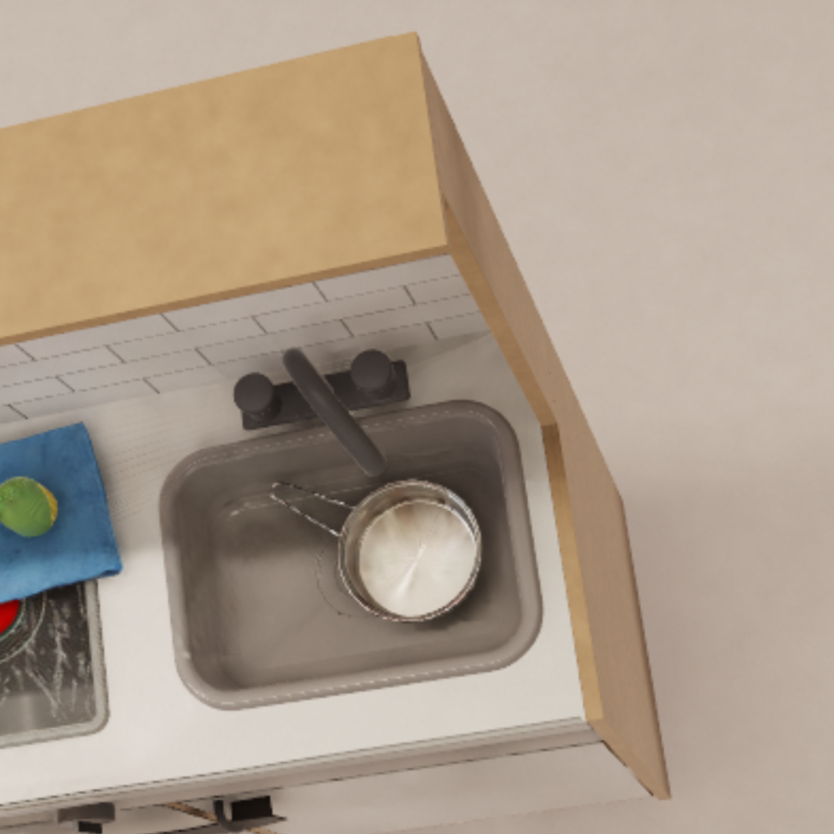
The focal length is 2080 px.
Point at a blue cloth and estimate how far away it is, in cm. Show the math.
Position in the image: (75, 462)
Opposite edges: (17, 440), (53, 588)
Apparent size = sqrt((53 - 17)^2 + (588 - 440)^2) = 152 px
Actual size: about 11.1 cm
Distance from the camera = focal length * actual size / apparent size = 2080 * 11.1 / 152 = 151.9 cm
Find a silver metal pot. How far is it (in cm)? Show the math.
Position in the image: (422, 566)
Opposite edges: (375, 489), (377, 616)
Apparent size = sqrt((377 - 375)^2 + (616 - 489)^2) = 127 px
Actual size: about 8.7 cm
Distance from the camera = focal length * actual size / apparent size = 2080 * 8.7 / 127 = 142.5 cm
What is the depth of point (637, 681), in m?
1.633
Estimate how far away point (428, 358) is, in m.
1.383
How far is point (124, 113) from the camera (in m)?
1.013
